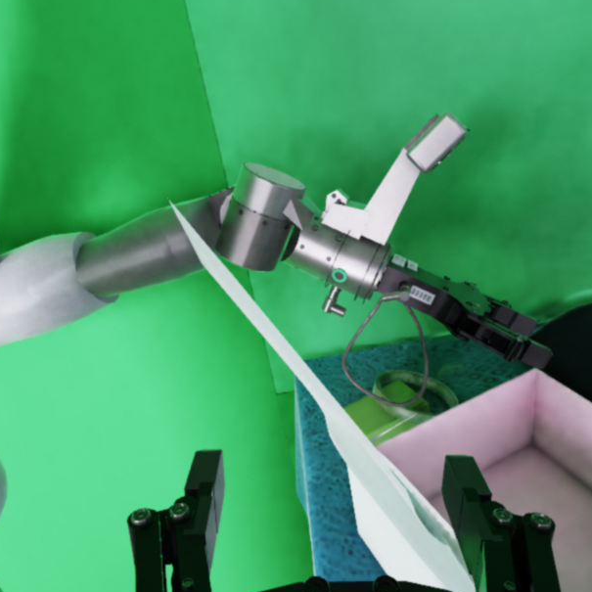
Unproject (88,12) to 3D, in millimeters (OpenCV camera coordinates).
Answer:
(-190, -260, 508)

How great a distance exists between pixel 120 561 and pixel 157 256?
0.61 metres

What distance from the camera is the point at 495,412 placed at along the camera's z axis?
1.521 feet

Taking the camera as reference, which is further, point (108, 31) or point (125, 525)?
point (125, 525)

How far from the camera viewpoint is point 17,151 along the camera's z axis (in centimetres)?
56.3

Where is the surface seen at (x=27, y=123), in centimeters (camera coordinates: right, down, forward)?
(-26.6, -17.1, 55.1)

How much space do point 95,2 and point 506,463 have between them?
0.56m

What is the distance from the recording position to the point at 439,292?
1.534 feet

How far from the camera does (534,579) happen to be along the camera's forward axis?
129 mm

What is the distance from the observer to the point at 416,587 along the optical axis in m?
0.12

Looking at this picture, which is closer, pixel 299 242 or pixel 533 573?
pixel 533 573

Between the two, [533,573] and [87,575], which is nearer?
[533,573]

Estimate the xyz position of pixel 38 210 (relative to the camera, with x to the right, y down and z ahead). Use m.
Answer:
(-0.276, -0.091, 0.593)

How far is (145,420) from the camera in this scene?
0.74 metres

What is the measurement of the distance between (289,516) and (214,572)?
0.17 m

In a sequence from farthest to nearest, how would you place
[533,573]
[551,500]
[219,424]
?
[219,424] → [551,500] → [533,573]

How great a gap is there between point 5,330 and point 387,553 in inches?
15.82

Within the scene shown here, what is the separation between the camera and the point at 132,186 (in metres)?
0.59

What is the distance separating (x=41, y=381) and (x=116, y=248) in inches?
11.69

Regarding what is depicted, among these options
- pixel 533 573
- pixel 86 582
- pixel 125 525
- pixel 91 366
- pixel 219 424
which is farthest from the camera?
pixel 86 582

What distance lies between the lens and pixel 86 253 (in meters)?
0.51

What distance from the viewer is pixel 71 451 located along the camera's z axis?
0.75 meters

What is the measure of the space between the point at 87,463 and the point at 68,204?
1.237ft
